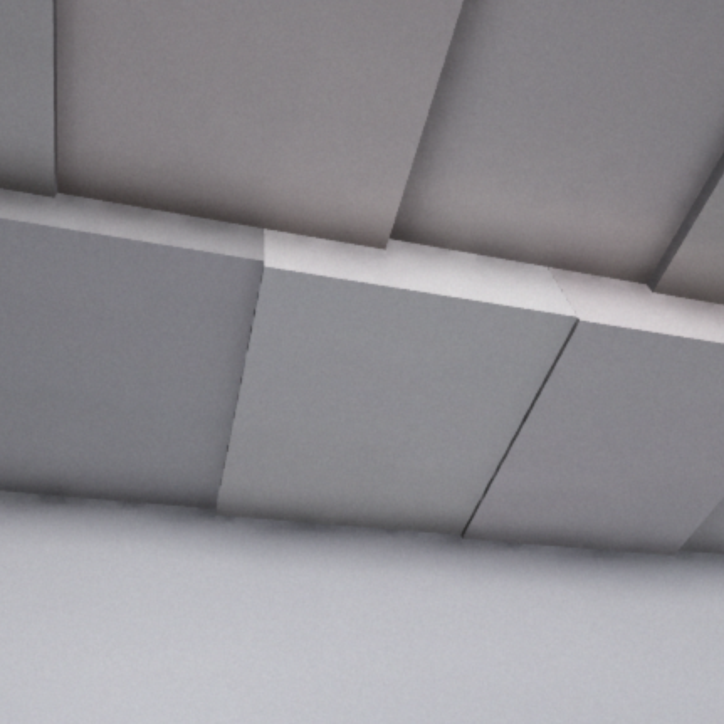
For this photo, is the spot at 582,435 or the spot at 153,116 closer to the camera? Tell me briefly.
The spot at 153,116 sits closer.
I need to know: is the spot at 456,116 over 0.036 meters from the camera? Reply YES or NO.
YES.
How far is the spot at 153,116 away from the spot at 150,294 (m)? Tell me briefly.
I'd say 0.020 meters.
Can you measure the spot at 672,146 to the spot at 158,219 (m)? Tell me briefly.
Approximately 0.066 meters.
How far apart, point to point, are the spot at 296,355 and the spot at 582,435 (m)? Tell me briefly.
About 0.045 meters.
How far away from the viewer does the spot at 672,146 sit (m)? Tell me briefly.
Looks like 0.093 meters.
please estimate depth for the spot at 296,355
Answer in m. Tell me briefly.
I'd estimate 0.091 meters.
